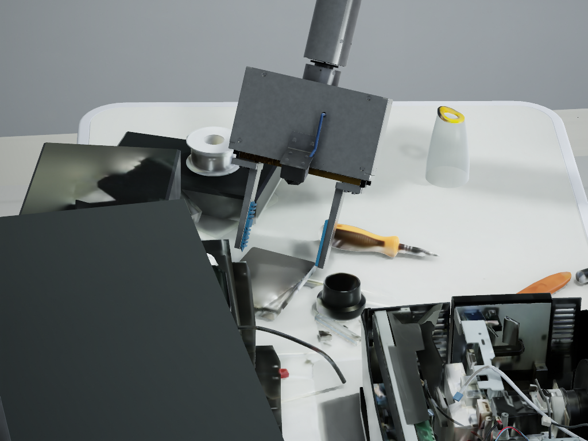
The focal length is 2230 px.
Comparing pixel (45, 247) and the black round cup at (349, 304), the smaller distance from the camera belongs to pixel (45, 247).
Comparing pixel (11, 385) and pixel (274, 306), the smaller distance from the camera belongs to pixel (11, 385).
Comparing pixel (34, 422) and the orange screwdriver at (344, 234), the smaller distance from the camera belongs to pixel (34, 422).
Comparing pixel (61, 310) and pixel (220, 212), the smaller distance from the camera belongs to pixel (61, 310).
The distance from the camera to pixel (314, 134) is 2.17 m.
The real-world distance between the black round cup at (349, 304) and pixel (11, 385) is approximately 0.77 m.
